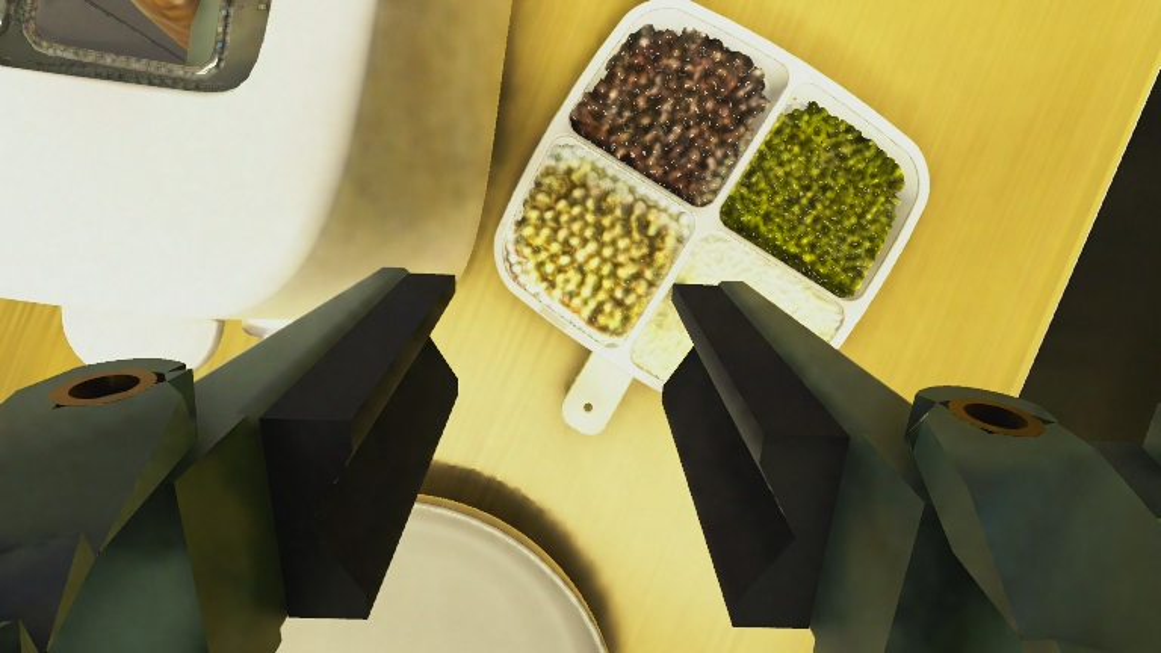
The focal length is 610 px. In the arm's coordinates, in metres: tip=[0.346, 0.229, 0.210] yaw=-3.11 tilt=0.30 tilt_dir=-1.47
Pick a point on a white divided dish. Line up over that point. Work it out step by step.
White divided dish: pixel (602, 375)
Spot straight below the gripper: (571, 315)
Offset right in the picture ≈ 0.015 m
Offset up in the picture ≈ -0.027 m
Picture right, in the arm's axes = (cos(yaw), sin(yaw)) = (cos(-3.11), sin(-3.11)) = (-1.000, -0.032)
Picture up, in the arm's axes = (-sin(yaw), cos(yaw)) = (0.032, -1.000)
Move = offset right * picture right + offset up * picture up = 0.015 * (-1.000, -0.032) + (-0.027) * (0.032, -1.000) = (-0.016, 0.027) m
Goal = tip + move = (0.346, 0.229) + (-0.016, 0.027) = (0.330, 0.256) m
Distance to move = sqrt((-0.016)^2 + 0.027^2) = 0.031 m
Lined up before the move (within 0.02 m)? 0.031 >= 0.02, so no
